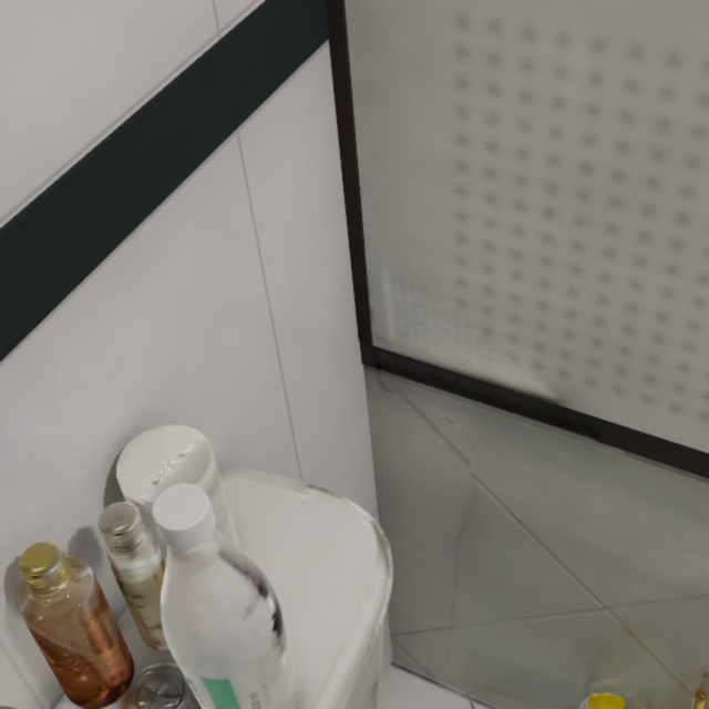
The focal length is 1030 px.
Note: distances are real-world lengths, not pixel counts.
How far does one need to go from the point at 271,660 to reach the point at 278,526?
182 millimetres

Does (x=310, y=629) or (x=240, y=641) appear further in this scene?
(x=310, y=629)

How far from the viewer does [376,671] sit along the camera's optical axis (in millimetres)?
823

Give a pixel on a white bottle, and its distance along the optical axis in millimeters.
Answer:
(236, 602), 552 millimeters

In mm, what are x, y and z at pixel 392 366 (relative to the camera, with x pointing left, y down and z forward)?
(-37, 11, 1003)

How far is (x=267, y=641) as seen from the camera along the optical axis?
580 millimetres

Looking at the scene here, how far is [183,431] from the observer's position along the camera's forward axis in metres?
0.685

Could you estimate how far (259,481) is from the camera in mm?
800

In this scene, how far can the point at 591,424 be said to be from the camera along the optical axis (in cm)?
92.5

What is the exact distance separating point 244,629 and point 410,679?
0.952 m

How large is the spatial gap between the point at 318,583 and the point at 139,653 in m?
0.132

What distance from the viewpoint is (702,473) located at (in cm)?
90.0

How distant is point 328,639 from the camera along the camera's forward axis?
70.2cm

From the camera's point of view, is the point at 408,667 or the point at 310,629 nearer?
the point at 310,629

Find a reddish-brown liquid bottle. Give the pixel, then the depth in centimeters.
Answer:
(74, 624), 60.7 centimeters

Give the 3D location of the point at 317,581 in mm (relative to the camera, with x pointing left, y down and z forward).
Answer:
(26, 161, 735)

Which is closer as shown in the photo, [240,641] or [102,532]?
[240,641]

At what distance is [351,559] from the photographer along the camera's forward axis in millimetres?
745

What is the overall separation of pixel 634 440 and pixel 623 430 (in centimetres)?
1.4
